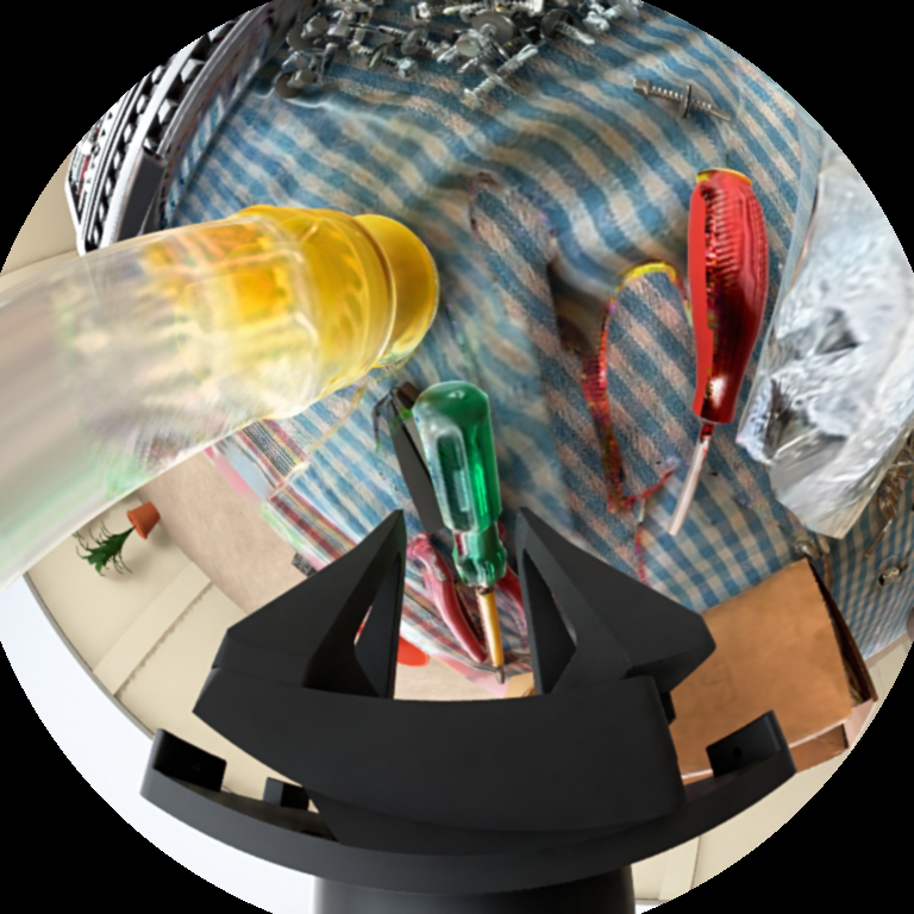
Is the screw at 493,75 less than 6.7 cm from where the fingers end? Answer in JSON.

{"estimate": false}

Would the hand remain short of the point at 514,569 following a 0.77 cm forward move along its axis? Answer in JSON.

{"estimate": true}

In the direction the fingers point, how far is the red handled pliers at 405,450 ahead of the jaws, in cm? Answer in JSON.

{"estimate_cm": 2.3}

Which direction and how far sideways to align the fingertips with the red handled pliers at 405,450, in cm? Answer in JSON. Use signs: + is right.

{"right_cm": -2.1}

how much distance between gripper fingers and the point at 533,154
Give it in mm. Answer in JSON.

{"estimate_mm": 125}

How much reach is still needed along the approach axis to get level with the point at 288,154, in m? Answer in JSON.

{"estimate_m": 0.051}

